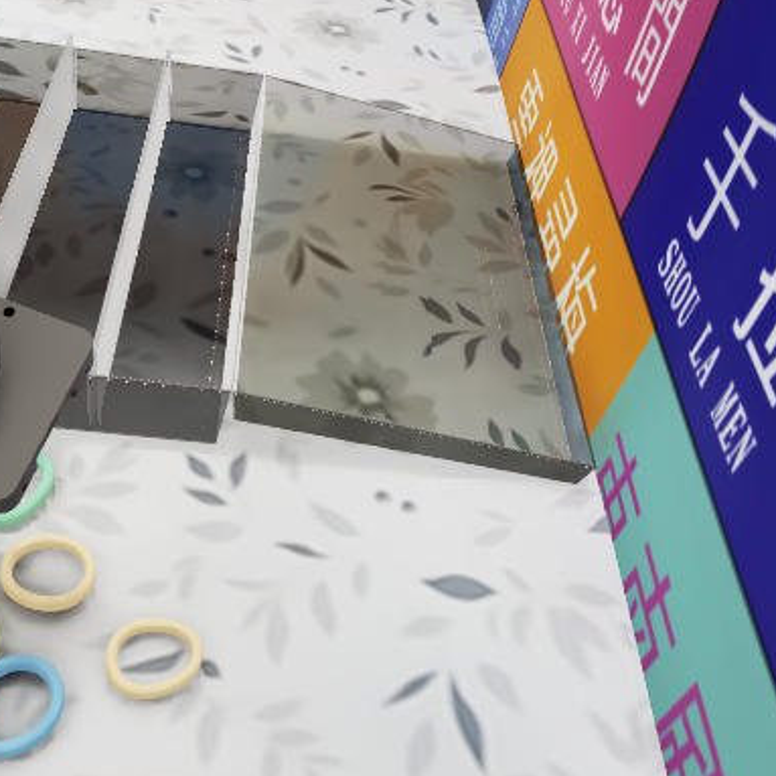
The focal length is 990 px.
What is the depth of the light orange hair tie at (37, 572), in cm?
42.3
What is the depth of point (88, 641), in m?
0.426
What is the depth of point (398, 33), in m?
0.883
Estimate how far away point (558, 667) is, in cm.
45.0
